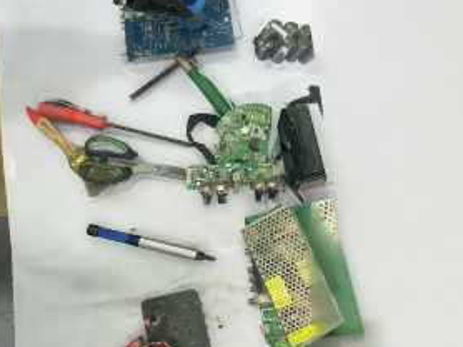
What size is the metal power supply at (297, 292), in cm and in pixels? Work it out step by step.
Real size ≈ 18.2 cm
Endpoints: (262, 215), (319, 338)
Size in pixels = √((319 - 262)² + (338 - 215)²) = 136 px
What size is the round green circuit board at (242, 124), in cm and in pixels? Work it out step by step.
Real size ≈ 8.1 cm
Endpoints: (242, 105), (242, 161)
Size in pixels = 161 - 105 = 56 px
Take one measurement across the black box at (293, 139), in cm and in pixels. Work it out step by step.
Real size ≈ 12.2 cm
Endpoints: (286, 108), (306, 188)
Size in pixels = √((306 - 286)² + (188 - 108)²) = 82 px
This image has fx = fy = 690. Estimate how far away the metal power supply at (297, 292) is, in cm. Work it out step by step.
Distance from the camera = focal length × real size / size in pixels = 690 × 18.2 / 136 = 92.3 cm
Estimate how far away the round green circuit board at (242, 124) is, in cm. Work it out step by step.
Distance from the camera = focal length × real size / size in pixels = 690 × 8.1 / 56 = 99.8 cm
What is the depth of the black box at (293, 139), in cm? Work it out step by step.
Distance from the camera = focal length × real size / size in pixels = 690 × 12.2 / 82 = 102.7 cm
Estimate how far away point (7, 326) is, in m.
1.312
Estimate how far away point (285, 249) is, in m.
0.922
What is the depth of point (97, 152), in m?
1.006
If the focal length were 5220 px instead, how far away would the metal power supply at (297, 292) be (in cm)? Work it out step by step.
Distance from the camera = focal length × real size / size in pixels = 5220 × 18.2 / 136 = 698.6 cm
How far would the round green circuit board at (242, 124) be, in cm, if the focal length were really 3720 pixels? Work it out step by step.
Distance from the camera = focal length × real size / size in pixels = 3720 × 8.1 / 56 = 538.1 cm
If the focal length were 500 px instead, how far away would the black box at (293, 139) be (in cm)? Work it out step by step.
Distance from the camera = focal length × real size / size in pixels = 500 × 12.2 / 82 = 74.4 cm
